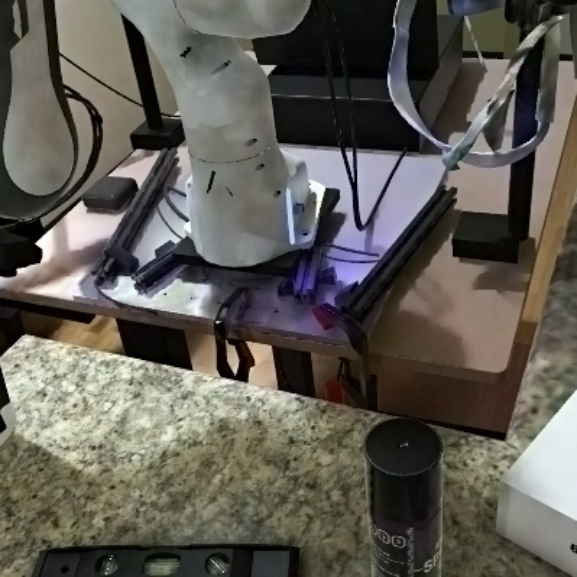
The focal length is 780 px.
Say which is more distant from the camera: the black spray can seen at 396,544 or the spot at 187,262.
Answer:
the spot at 187,262
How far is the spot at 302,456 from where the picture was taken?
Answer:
0.740 m
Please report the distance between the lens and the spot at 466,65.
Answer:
1.564 m
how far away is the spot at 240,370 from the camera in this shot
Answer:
1.003 m
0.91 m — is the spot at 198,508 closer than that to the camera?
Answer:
yes
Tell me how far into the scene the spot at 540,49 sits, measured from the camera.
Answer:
0.876 m
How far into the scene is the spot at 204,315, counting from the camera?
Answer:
0.990 m
